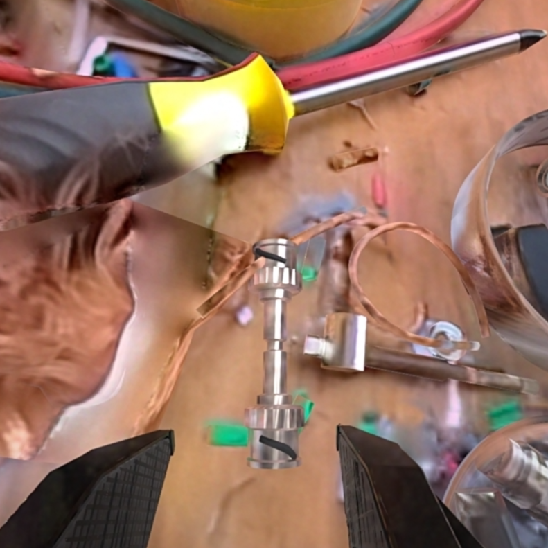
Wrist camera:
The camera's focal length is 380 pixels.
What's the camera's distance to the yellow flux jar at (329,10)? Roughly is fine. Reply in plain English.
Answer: Around 0.11 meters.
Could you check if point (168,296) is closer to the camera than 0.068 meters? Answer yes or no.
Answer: No
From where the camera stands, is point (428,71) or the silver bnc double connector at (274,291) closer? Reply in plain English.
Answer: Looks like the silver bnc double connector at (274,291).
